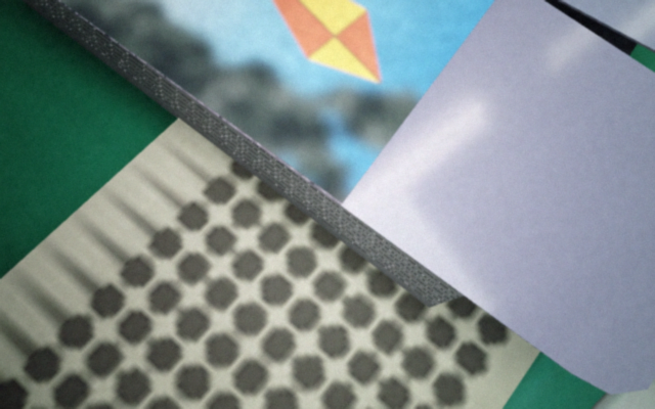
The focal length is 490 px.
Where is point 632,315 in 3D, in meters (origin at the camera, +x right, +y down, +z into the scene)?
(0.068, 0.025, 0.111)

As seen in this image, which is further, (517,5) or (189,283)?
(189,283)

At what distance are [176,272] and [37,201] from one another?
0.05 m

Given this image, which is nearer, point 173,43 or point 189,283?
point 173,43

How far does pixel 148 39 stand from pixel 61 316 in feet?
0.27

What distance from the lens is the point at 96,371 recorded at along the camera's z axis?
13.8 cm

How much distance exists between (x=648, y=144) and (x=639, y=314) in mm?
40

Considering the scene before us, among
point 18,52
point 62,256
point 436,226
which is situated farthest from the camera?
point 18,52

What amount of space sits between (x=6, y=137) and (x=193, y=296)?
0.263 feet

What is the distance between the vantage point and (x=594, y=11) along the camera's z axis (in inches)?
4.92

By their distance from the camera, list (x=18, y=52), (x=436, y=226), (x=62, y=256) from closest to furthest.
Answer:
(x=436, y=226) < (x=62, y=256) < (x=18, y=52)

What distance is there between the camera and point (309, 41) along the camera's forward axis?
12.1 cm

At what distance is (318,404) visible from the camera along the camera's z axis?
0.461ft

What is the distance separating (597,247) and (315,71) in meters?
0.08

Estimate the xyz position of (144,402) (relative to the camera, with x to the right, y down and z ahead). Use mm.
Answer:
(-50, 55, 137)

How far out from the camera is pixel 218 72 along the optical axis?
118 mm

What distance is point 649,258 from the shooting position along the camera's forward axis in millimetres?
113

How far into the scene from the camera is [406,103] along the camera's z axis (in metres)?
0.12

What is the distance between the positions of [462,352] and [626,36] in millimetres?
96

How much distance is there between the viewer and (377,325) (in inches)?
5.85

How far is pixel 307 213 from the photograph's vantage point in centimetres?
15.5

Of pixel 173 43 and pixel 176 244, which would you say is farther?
pixel 176 244

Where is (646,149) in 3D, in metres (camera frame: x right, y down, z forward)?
(0.076, -0.013, 0.118)
